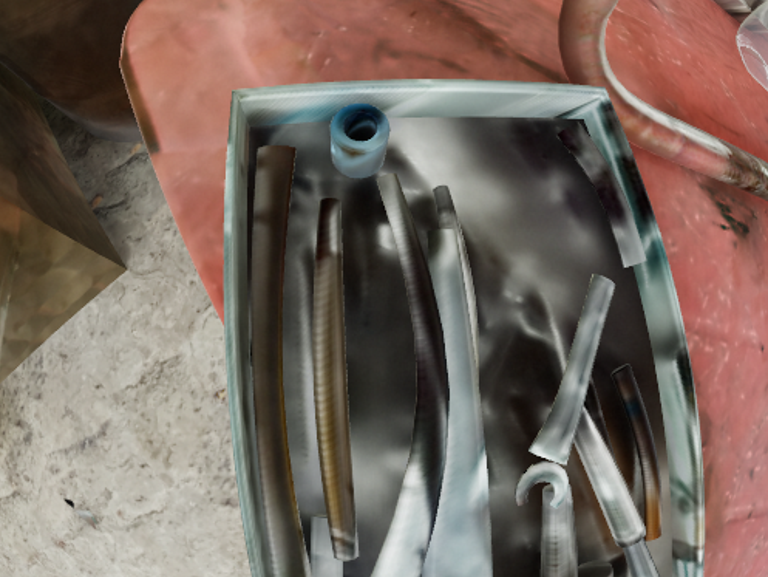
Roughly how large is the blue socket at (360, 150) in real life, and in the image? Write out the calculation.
Actual size ≈ 2.5 cm
Opposite edges: (360, 104), (360, 177)
Apparent size = 177 - 104 = 73 px
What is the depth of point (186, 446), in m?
0.678
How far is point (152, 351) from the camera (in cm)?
73.0
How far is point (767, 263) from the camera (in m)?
0.188
